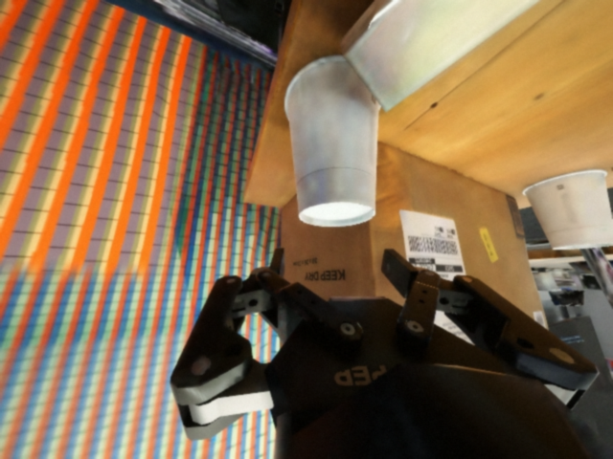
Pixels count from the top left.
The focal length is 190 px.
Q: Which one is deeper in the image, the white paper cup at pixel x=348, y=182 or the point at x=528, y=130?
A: the point at x=528, y=130
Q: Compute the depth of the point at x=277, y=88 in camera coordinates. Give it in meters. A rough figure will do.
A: 0.17 m
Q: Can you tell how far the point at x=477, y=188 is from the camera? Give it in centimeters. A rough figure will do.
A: 31 cm
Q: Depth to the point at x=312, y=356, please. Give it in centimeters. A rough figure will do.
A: 7 cm
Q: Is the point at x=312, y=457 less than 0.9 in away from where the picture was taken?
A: nope
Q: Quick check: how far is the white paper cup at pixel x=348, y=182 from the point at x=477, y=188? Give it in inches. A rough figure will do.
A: 12 in
